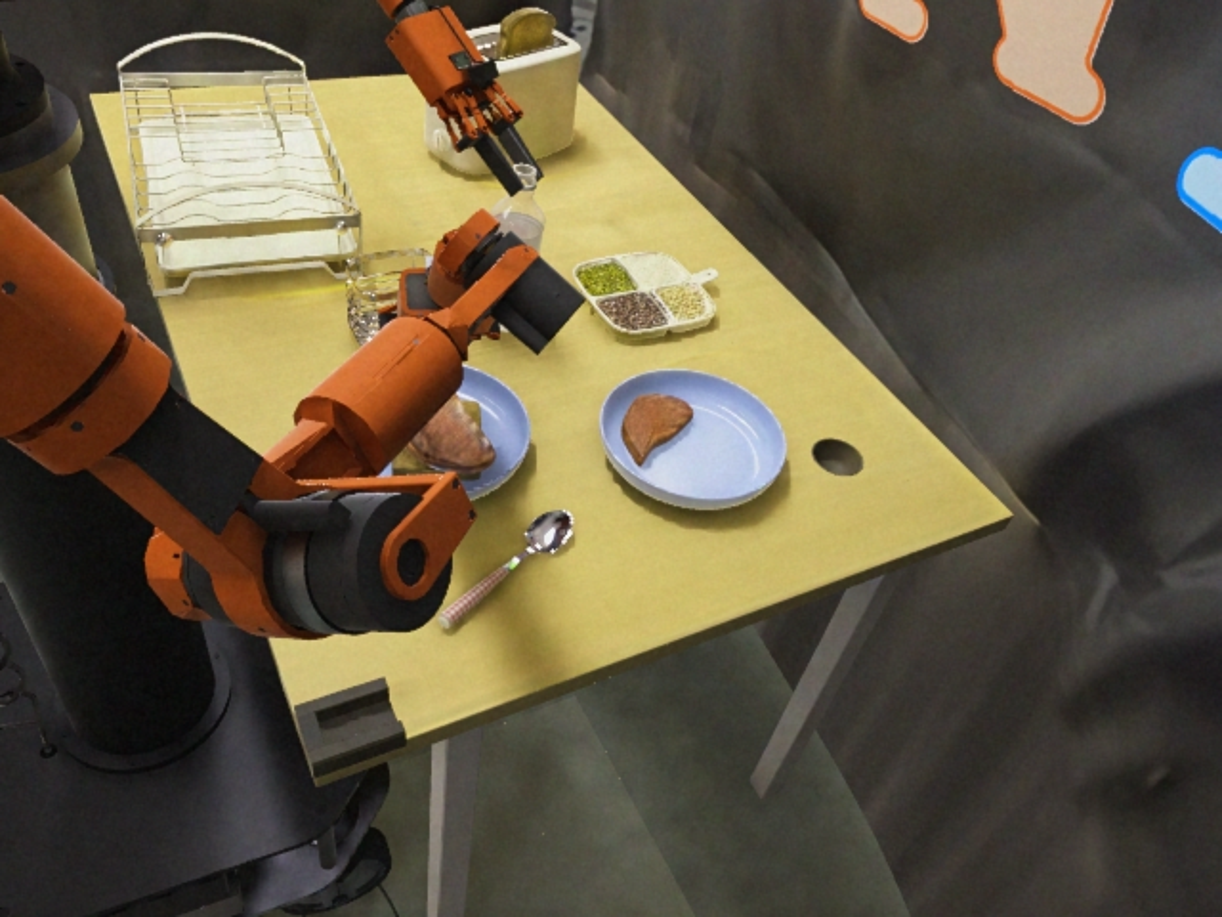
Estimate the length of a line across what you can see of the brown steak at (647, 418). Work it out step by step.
True size ≈ 6.4 cm
Opposite edges: (632, 403), (670, 441)
Apparent size = √((670 - 632)² + (441 - 403)²) = 54 px
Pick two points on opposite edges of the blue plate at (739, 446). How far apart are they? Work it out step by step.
True size ≈ 21.2 cm
Opposite edges: (599, 416), (784, 462)
Apparent size = √((784 - 599)² + (462 - 416)²) = 191 px
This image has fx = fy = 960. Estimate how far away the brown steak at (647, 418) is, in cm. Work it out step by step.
Distance from the camera = focal length × true size / apparent size = 960 × 6.4 / 54 = 113.8 cm
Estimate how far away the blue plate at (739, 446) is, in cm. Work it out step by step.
Distance from the camera = focal length × true size / apparent size = 960 × 21.2 / 191 = 106.6 cm
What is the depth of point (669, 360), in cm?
120.7
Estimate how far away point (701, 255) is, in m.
1.394
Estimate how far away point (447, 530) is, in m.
0.425
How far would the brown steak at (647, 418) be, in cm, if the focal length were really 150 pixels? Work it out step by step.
Distance from the camera = focal length × true size / apparent size = 150 × 6.4 / 54 = 17.8 cm
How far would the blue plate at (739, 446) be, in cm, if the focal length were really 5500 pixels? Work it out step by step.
Distance from the camera = focal length × true size / apparent size = 5500 × 21.2 / 191 = 610.5 cm
